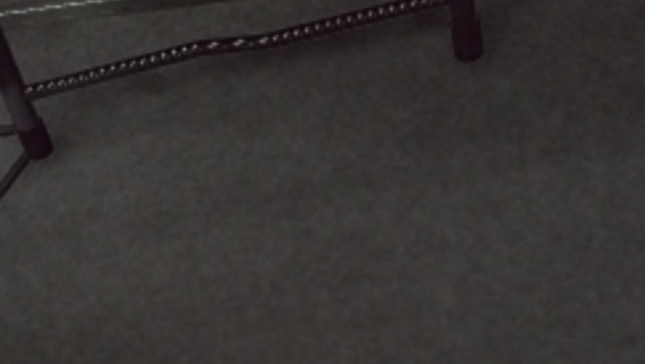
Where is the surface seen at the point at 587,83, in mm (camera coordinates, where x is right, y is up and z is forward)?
(236, 88, 1212)

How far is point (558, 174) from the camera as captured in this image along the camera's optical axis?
45.91 inches

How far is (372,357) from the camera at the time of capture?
1.101 metres

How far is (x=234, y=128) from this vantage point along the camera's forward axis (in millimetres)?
1253

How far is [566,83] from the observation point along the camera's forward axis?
121.6 centimetres

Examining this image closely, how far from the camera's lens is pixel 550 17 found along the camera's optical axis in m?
1.261

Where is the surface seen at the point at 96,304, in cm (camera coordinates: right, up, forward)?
(-19.7, -10.7, 117.2)

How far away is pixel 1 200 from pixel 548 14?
541 millimetres

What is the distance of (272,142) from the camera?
123.7cm

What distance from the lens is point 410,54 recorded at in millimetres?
1265

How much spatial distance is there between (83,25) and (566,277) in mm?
560

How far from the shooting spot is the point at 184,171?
1235 millimetres

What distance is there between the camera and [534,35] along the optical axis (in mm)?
1252

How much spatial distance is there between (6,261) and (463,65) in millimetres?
456

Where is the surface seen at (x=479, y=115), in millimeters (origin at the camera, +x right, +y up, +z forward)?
(140, 60, 1214)
